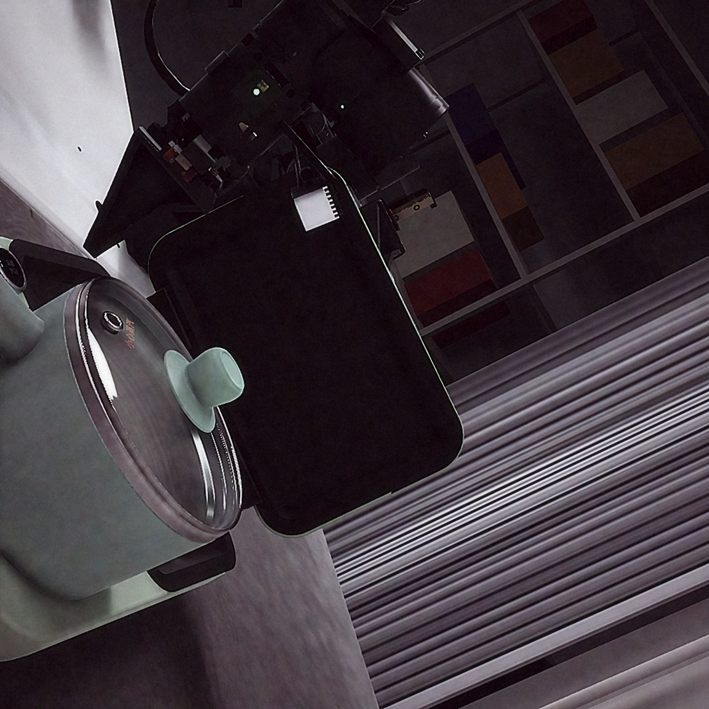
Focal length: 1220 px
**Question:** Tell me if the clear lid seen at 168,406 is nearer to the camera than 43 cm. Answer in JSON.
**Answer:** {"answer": false}

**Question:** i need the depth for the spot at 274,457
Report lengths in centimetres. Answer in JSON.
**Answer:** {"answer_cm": 94.0}

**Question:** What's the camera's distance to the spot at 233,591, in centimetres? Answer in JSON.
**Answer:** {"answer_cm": 104.5}

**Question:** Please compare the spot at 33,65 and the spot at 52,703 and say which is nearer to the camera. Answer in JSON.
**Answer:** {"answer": "spot at 52,703"}

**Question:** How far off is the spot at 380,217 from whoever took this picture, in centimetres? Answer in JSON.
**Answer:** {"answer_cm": 102.8}

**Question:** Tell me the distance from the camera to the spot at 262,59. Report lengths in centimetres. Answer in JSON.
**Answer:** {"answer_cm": 71.6}

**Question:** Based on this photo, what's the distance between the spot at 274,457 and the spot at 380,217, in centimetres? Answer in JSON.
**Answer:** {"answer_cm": 23.0}

